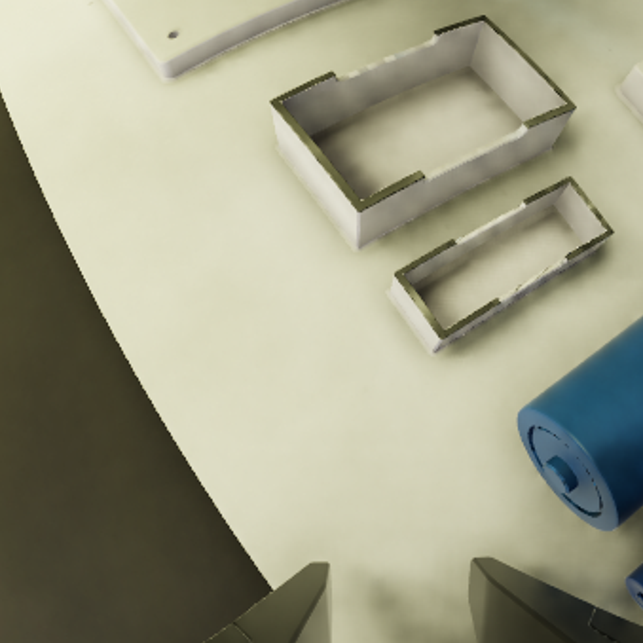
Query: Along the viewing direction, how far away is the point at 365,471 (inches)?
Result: 4.6 in
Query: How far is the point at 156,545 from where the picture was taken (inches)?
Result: 4.8 in
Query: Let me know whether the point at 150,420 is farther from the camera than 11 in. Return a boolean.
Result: false
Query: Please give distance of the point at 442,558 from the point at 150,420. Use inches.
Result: 3.1 in
